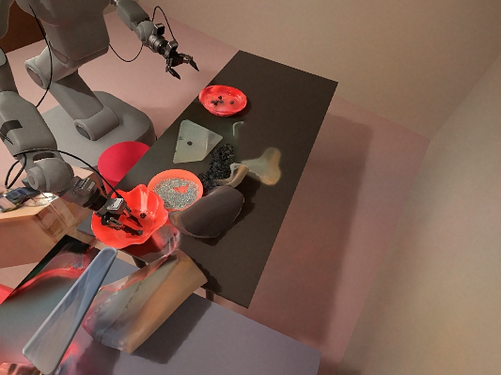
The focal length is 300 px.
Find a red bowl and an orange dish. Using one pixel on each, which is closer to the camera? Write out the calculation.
Red bowl: at (211, 92), depth ≈ 147.1 cm
Orange dish: at (190, 177), depth ≈ 114.2 cm
Compare the depths: 114.2 < 147.1
Closer to the camera: orange dish
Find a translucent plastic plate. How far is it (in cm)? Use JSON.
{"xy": [193, 132], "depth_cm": 130.6}
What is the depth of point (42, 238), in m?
1.357
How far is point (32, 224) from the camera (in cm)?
126.2
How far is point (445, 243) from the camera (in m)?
1.051
